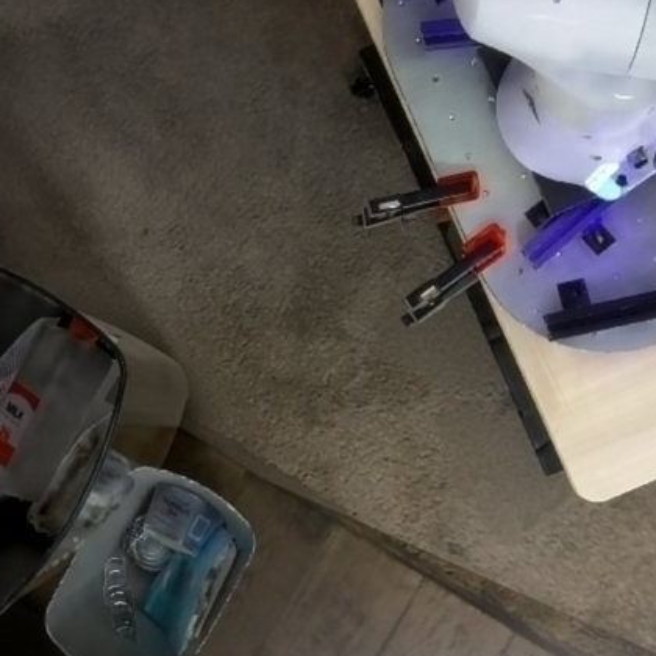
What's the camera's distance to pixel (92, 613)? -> Pixel (92, 613) sits about 6.3 ft away.
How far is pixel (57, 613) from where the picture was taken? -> It's 5.9 ft away.
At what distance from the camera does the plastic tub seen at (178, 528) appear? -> 6.3 ft, roughly.
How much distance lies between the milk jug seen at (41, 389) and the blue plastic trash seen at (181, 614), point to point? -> Straight line: 1.3 ft.
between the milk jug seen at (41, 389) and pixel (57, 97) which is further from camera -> Probably pixel (57, 97).
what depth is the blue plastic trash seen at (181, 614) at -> Close to 6.4 ft.
